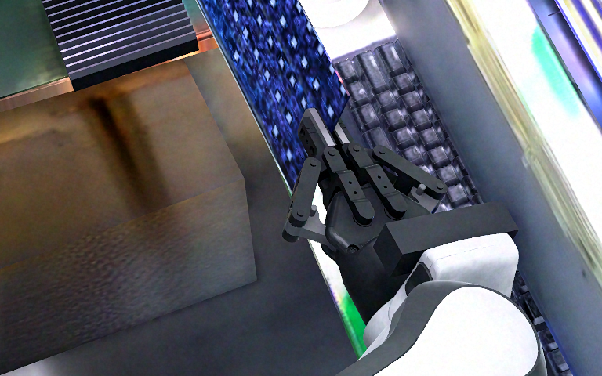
The range from the camera to the point at (382, 276) is 4.0 ft.
The camera is separated from the point at (19, 152) by 6.9 ft.
The point at (408, 370) has a depth from the camera of 3.4 ft.
In this image, the depth of the point at (230, 283) is roughly 7.4 ft.
The distance from the camera to the point at (106, 283) exceeds that to the point at (272, 131) by 2.5 ft.
